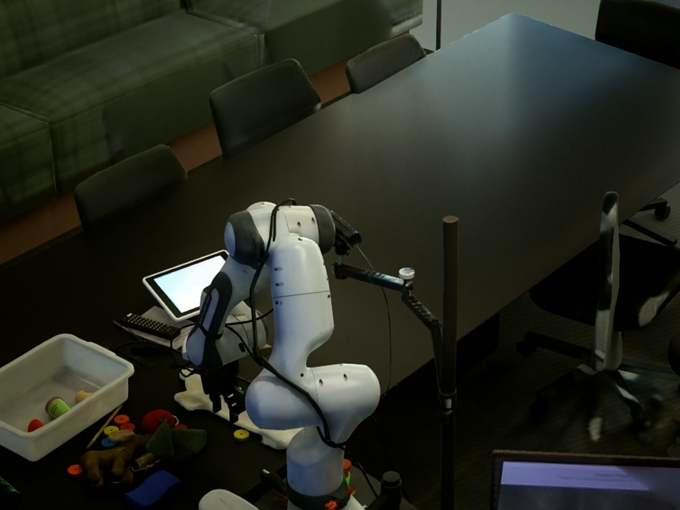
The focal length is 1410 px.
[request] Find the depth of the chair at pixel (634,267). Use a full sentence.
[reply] Relative to the camera, the chair at pixel (634,267) sits at a depth of 450 cm.
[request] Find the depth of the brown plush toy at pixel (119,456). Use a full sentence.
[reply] Relative to the camera, the brown plush toy at pixel (119,456) sits at a depth of 320 cm.
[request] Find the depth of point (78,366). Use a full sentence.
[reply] Relative to the camera, point (78,366) sits at a depth of 355 cm.
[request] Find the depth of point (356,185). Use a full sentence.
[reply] Relative to the camera, point (356,185) sits at a depth of 447 cm.
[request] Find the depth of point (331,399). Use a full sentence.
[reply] Relative to the camera, point (331,399) sits at a depth of 261 cm.
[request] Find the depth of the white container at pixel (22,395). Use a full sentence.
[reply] Relative to the camera, the white container at pixel (22,395) sits at a depth of 348 cm.
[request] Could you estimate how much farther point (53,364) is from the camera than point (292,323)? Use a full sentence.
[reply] The depth of point (53,364) exceeds that of point (292,323) by 94 cm.
